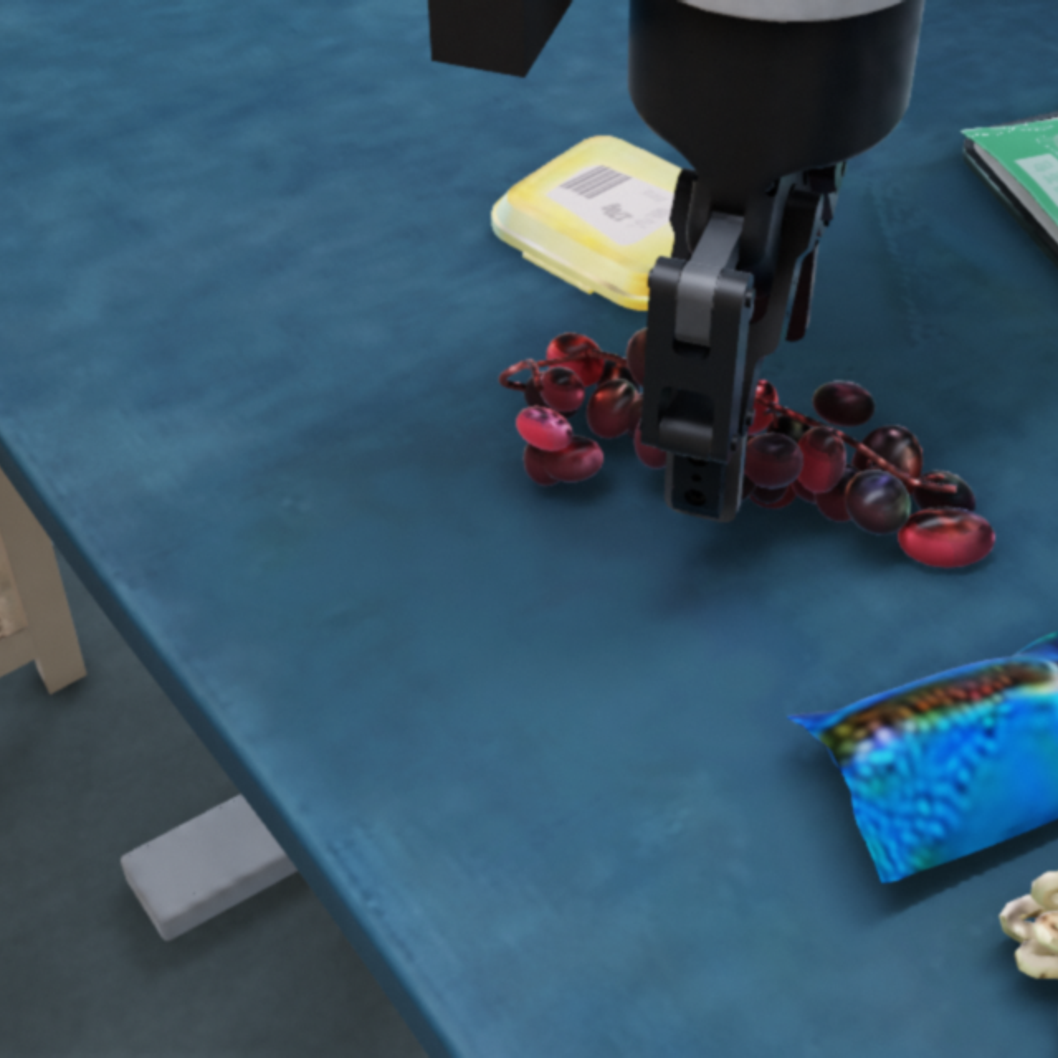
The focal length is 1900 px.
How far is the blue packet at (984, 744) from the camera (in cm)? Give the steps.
Actual span ≈ 4.8 cm
Endpoints: (957, 668), (1017, 834)
Span in the image = √((1017 − 957)² + (834 − 668)²) = 177 px
Distance = focal length × actual span / span in the image = 1900 × 4.8 / 177 = 51.5 cm
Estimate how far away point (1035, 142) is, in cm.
72.4
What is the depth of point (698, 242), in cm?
49.6
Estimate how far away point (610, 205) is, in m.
0.699
